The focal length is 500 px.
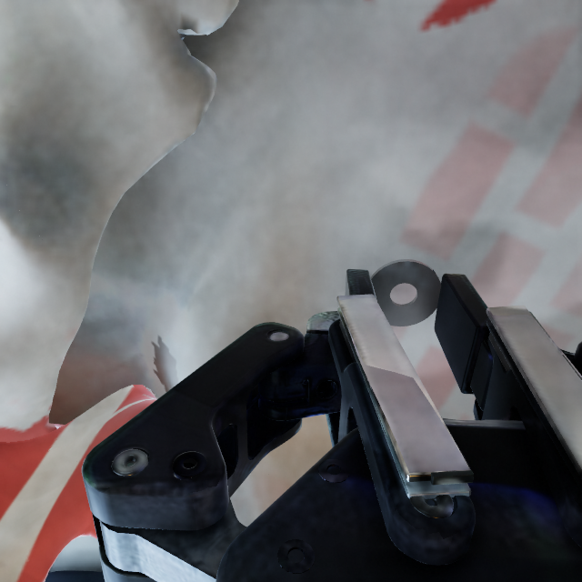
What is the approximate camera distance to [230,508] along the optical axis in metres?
0.08

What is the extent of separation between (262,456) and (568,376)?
0.07 meters

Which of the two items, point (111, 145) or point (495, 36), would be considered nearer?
point (111, 145)

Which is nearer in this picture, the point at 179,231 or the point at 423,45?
the point at 423,45

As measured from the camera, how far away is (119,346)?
0.730 feet

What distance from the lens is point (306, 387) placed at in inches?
4.77

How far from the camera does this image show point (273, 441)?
121 mm

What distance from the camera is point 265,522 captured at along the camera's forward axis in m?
0.07

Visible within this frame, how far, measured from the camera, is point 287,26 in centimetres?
15.5

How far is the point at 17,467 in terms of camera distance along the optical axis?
0.18 meters

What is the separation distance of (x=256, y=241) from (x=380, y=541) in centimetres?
12.8

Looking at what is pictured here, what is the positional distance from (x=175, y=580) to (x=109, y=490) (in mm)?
18

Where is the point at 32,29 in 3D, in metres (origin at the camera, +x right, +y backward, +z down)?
(-0.055, -0.108, -0.056)

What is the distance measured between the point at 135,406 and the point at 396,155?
0.15 metres

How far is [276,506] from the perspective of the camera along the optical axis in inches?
3.06

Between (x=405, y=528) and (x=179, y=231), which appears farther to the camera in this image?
(x=179, y=231)

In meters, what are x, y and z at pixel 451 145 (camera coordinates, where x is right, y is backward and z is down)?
(0.056, -0.175, -0.050)
